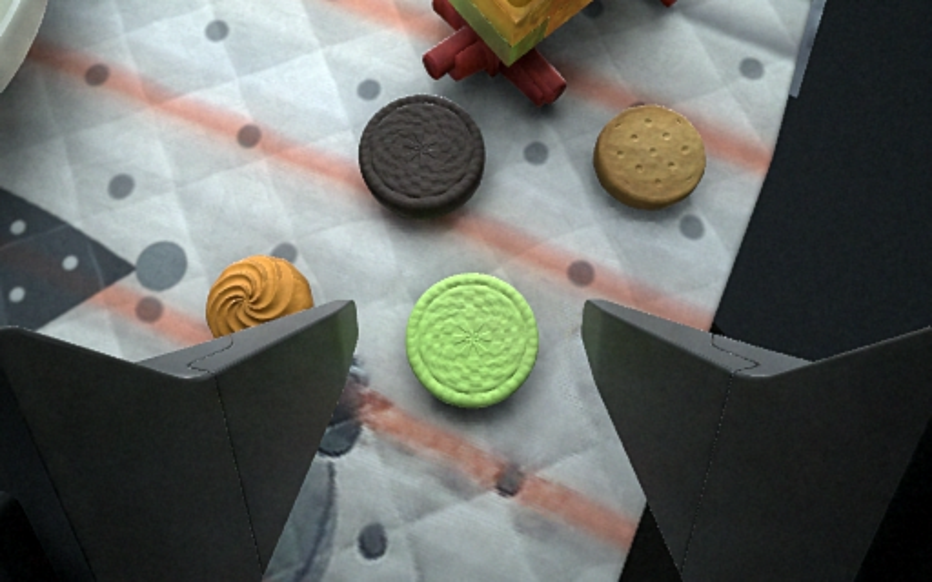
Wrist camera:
The round plain biscuit at (639, 166) — how much sideways and how much up or down to line up?

Right by 0.058 metres / up by 0.035 metres

The green round disc at (483, 364) — how much sideways and how much up or down to line up?

Right by 0.004 metres / down by 0.020 metres

The dark chocolate cookie at (435, 170) — how much sideways and how much up or down to line up?

Left by 0.011 metres / up by 0.034 metres

The point at (144, 4) — how much sideways and how much up or down to line up?

Left by 0.124 metres / up by 0.091 metres

The point at (90, 68) — how much sideways and how much up or down to line up?

Left by 0.140 metres / up by 0.068 metres

The point at (572, 168) — how much sideways and how much up or down to line up?

Right by 0.037 metres / up by 0.034 metres

how far ahead along the gripper direction is the green round disc at (483, 364)

~0.012 metres

find the forward offset of the point at (90, 68) from the fingertips along the tool axis

~0.076 metres

